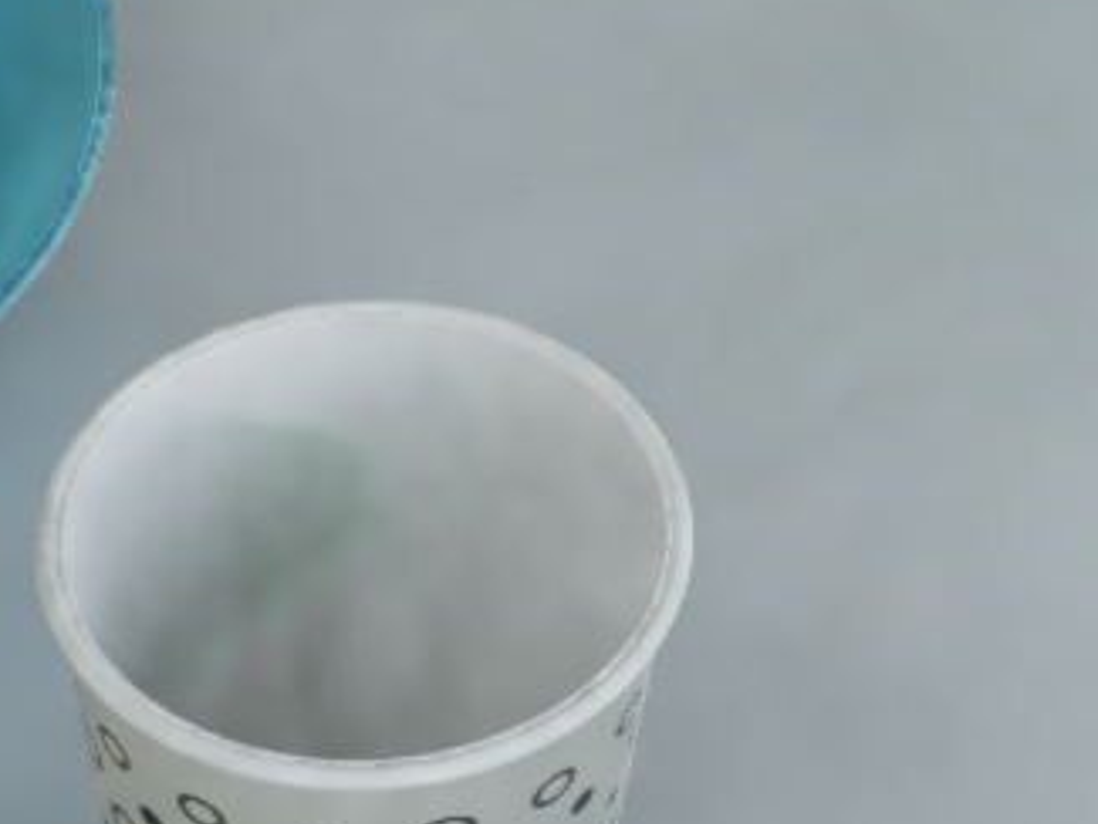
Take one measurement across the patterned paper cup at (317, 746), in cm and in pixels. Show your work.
Real size ≈ 7.7 cm
Edges: (75, 685), (618, 822)
Apparent size = √((618 − 75)² + (822 − 685)²) = 560 px
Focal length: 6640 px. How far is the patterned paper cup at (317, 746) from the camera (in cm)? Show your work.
Depth = focal length × real size ÷ apparent size = 6640 × 7.7 ÷ 560 = 91.3 cm
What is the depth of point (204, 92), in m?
1.077
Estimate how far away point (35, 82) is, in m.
1.006
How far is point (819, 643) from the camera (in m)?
1.012
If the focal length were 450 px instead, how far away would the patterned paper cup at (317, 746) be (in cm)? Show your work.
Depth = focal length × real size ÷ apparent size = 450 × 7.7 ÷ 560 = 6.2 cm
